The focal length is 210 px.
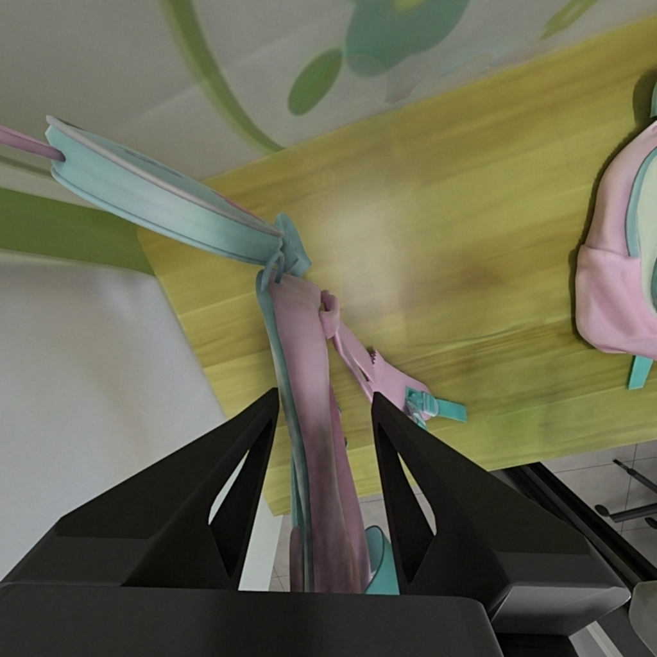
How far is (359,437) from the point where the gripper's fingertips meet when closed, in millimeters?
312

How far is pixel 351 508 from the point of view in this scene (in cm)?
13.5

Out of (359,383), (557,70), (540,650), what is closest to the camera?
(540,650)

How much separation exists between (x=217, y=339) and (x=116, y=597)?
1.101ft

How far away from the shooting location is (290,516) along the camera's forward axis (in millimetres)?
1440

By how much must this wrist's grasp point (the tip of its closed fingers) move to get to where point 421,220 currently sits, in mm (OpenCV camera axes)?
(124, -180, 172)

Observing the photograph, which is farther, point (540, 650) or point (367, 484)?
point (367, 484)

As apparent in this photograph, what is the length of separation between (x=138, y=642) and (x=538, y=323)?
446 millimetres

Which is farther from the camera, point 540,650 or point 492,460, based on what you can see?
point 492,460

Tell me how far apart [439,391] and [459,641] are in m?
0.367

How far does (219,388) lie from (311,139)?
379 millimetres

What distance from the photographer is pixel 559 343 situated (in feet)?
1.065

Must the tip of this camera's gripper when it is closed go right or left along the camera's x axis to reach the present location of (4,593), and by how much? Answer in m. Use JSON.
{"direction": "left", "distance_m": 0.042}

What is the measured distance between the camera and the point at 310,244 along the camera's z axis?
0.293 m

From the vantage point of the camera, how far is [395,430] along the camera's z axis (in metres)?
0.076

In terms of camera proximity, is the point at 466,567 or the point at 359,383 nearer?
the point at 466,567

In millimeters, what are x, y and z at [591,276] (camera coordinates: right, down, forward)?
(338, -67, 274)

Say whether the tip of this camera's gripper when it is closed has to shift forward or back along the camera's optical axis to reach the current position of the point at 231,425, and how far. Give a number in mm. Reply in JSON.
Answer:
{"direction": "back", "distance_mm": 43}

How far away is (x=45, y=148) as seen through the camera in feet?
0.209

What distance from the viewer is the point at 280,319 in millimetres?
89

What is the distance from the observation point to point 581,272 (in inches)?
11.14

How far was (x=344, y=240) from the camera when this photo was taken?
0.291 m

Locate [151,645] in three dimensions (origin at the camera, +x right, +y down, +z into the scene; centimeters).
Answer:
(-2.2, 3.9, 2.6)

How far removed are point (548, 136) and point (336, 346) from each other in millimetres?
370

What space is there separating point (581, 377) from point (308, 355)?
1.604 ft

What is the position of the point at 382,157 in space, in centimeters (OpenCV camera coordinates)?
(6.7, -21.2, 26.5)

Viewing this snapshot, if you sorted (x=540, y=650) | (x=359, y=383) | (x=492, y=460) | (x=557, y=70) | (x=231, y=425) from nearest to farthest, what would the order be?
1. (x=540, y=650)
2. (x=231, y=425)
3. (x=359, y=383)
4. (x=557, y=70)
5. (x=492, y=460)
